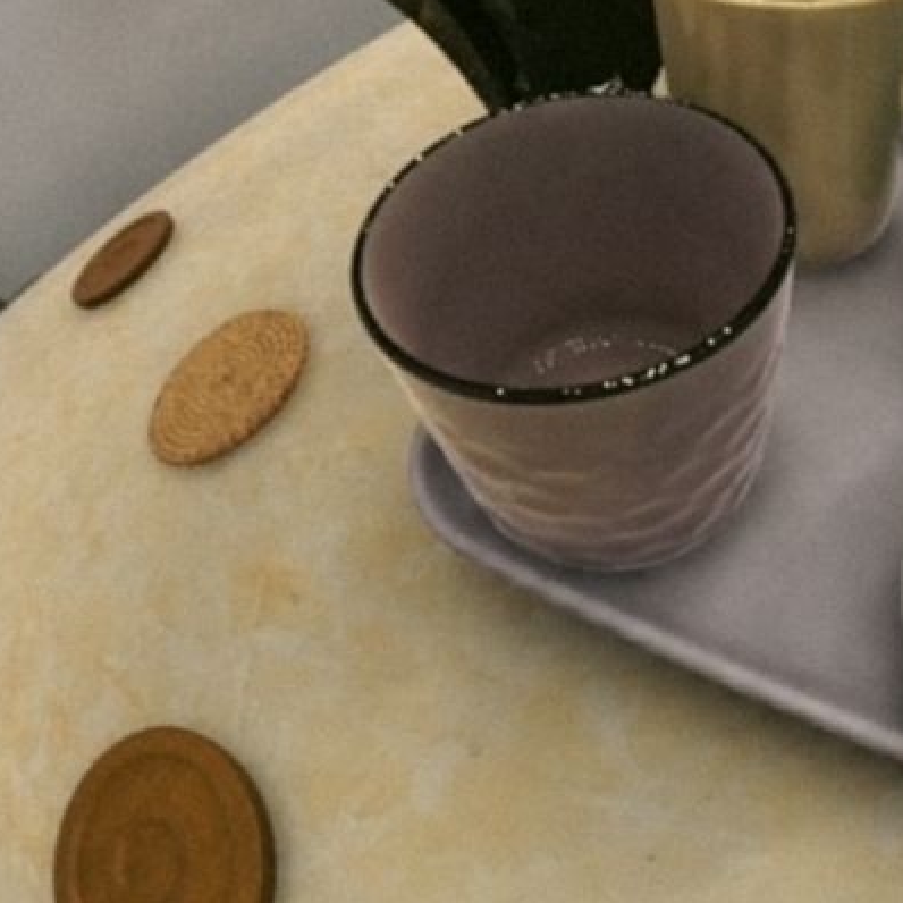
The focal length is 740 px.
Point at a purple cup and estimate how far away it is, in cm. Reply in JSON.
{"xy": [631, 339], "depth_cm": 22.1}
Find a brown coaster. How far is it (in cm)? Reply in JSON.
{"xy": [178, 822], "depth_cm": 21.6}
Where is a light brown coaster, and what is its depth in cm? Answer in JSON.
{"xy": [232, 393], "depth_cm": 36.6}
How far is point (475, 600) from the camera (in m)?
0.244
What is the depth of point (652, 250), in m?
0.197
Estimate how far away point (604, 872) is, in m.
0.171
